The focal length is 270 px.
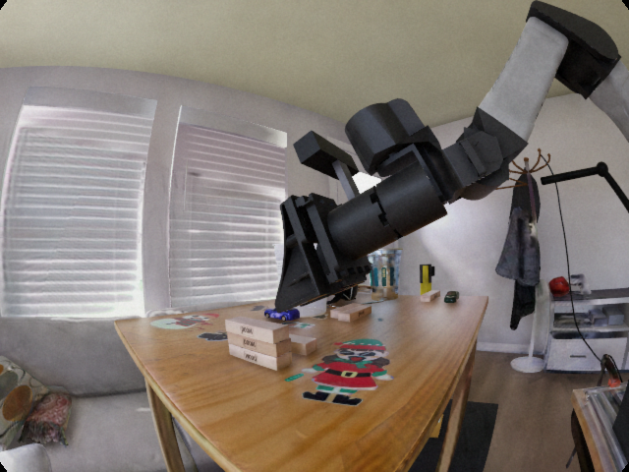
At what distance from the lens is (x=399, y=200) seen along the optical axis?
0.216 metres

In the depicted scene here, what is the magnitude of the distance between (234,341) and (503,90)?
38.3 centimetres

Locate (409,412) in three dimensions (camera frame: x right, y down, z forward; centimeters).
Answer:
(6.7, 12.4, 15.1)

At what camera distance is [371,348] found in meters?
0.294

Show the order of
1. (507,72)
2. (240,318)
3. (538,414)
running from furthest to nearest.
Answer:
(538,414)
(240,318)
(507,72)

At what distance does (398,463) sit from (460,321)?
1.047 feet

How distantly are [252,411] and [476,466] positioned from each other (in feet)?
2.637

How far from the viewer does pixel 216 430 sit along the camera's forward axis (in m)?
0.135

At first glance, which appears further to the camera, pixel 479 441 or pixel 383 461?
pixel 479 441

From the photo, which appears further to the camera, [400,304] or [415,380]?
[400,304]

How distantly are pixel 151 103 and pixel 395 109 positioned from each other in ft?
5.551

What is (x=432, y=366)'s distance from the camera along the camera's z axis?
8.76 inches

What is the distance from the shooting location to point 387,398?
0.176 m

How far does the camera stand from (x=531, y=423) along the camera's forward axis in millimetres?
898

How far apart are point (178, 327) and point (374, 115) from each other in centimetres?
41.5

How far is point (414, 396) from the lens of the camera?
172 mm

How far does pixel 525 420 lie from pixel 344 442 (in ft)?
5.761

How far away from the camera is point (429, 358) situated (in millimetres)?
243

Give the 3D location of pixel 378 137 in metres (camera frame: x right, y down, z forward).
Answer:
(0.058, -0.089, 0.223)

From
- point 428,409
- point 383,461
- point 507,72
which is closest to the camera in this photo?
point 383,461

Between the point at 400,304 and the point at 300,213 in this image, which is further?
the point at 400,304

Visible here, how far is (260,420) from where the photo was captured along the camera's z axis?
0.152 m

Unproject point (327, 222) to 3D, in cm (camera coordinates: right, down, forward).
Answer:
(1.3, -1.3, 25.7)
